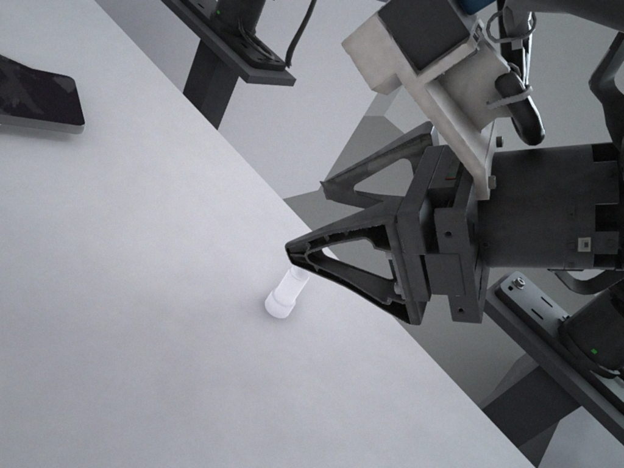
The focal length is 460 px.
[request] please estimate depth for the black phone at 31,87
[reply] 35.9 cm
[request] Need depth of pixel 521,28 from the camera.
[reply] 17.5 cm
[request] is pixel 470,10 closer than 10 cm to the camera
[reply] no
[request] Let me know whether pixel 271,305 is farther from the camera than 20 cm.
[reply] yes
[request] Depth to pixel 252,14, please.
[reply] 66.0 cm
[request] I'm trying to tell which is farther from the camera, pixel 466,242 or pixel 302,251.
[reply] pixel 302,251
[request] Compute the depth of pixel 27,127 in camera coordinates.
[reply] 33.6 cm
